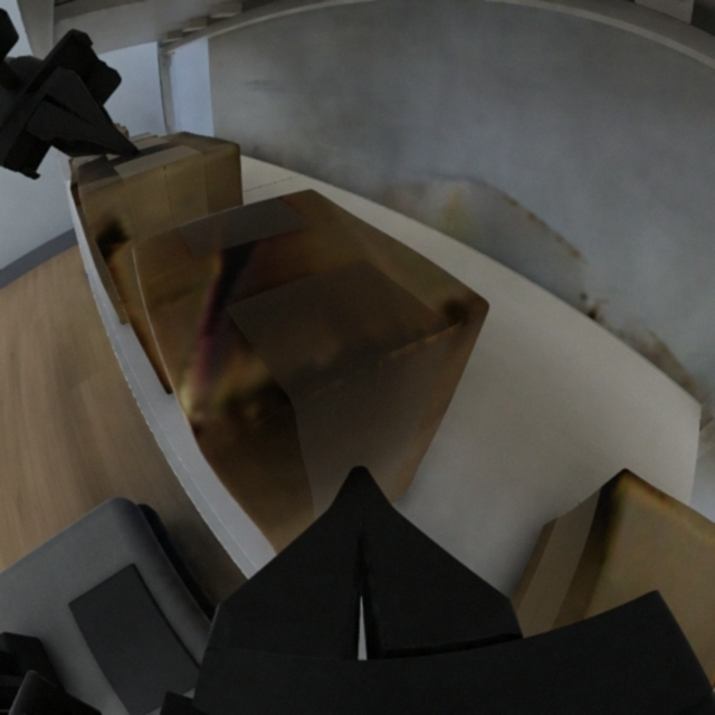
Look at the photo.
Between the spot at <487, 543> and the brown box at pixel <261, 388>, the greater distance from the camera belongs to the spot at <487, 543>.
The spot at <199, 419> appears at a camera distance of 6.2 cm.
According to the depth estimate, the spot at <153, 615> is 32.5 cm from the camera.
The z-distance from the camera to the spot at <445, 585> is 4.4 cm.
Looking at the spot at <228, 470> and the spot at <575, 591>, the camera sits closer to the spot at <228, 470>.
